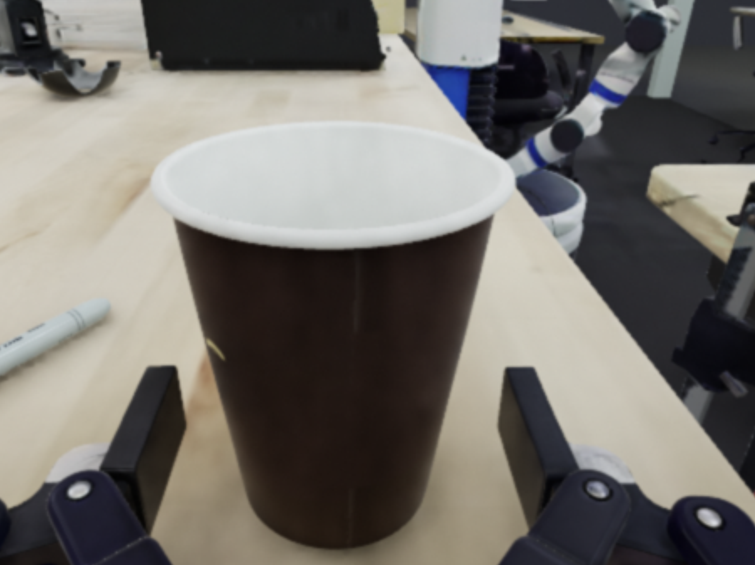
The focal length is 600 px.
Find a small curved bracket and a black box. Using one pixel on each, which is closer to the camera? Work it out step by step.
Small curved bracket: at (62, 79), depth ~ 69.3 cm
Black box: at (265, 9), depth ~ 84.8 cm
Compare the depths: 69.3 < 84.8
Answer: small curved bracket
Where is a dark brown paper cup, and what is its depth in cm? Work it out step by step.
Pixel: (338, 223)
Edge pixels: (243, 487), (351, 120)
Size in pixels = sqrt((351 - 243)**2 + (487 - 120)**2) = 383 px
Real size ~ 11.6 cm
Distance = focal length * real size / size in pixels = 600 * 11.6 / 383 = 18.2 cm
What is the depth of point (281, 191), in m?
0.191
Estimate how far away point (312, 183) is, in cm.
19.4
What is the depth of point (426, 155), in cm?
18.0
